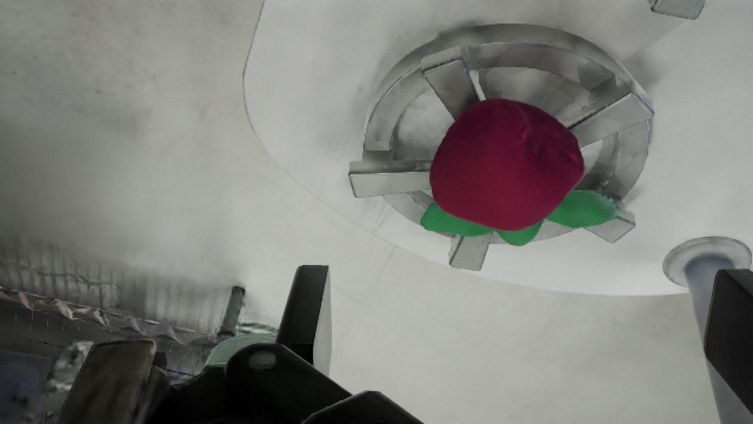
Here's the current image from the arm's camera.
Am I, at my fingertips, closer than 7 inches to the pink plush beet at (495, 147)? Answer: Yes.
What's the offset between my fingertips and the point at (674, 287), per axis of my own frame? Answer: Should be 5.4 inches right, 4.3 inches down and 8.7 inches forward.
How far across, left or right, is the point at (334, 111) from the jaws? Answer: Should be 2.2 inches left.
side-to-side offset of the point at (572, 74) from fingertips Answer: Just about 1.8 inches right.
Would moving the gripper 4 inches in its pointing direction leave it still before the point at (572, 74)? Answer: Yes.
